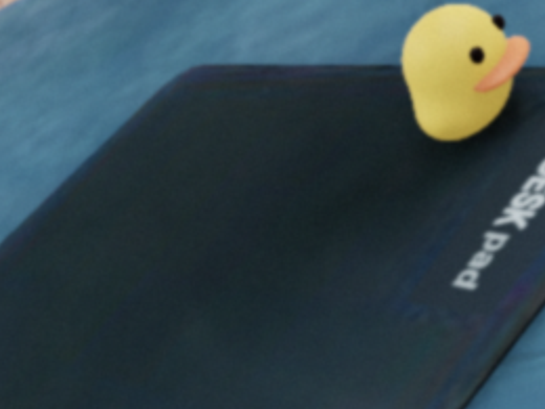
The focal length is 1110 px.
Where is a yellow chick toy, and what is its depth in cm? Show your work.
Location: (466, 74)
Endpoints: (426, 131), (484, 10)
Size in the image = sqrt((484 - 426)**2 + (131 - 10)**2) = 134 px
True size ~ 3.6 cm
Depth = focal length * true size / size in the image = 1110 * 3.6 / 134 = 29.8 cm
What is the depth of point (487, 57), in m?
0.307
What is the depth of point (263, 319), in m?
0.312
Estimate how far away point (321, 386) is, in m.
0.278
